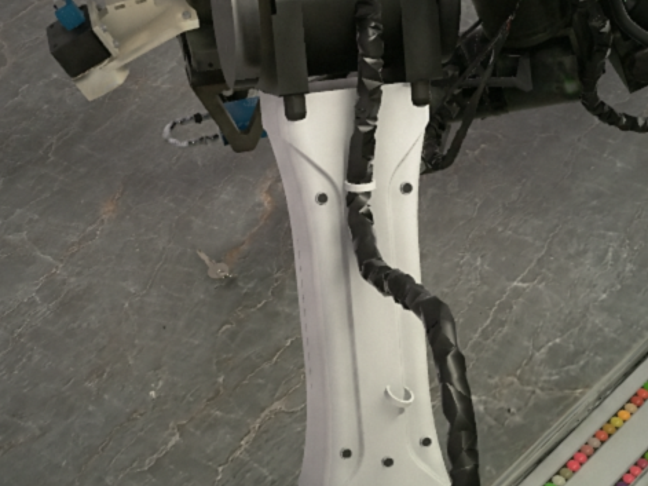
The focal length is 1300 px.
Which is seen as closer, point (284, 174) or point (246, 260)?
point (284, 174)

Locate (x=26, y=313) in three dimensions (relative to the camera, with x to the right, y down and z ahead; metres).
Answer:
(-0.196, 0.046, 0.851)

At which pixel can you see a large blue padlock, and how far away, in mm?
[205,139], 868 mm

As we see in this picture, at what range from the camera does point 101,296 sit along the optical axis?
2.838ft

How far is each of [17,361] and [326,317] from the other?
13.88 inches

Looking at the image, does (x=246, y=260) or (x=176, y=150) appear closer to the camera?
(x=246, y=260)

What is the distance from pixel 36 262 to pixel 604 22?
0.40 meters

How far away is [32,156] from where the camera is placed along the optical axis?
964 mm

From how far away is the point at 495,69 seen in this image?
0.81 meters

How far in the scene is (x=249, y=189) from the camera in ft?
3.11

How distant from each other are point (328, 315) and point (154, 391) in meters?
0.30

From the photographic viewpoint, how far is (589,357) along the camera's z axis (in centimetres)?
84.6

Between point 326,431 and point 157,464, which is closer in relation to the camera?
point 326,431

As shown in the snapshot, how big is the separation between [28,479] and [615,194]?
0.47 metres

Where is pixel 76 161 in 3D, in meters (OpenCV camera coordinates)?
(-0.184, -0.060, 0.962)

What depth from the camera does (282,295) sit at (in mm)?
873

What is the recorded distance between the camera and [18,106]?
39.59 inches

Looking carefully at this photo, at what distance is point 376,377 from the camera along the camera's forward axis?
538 mm
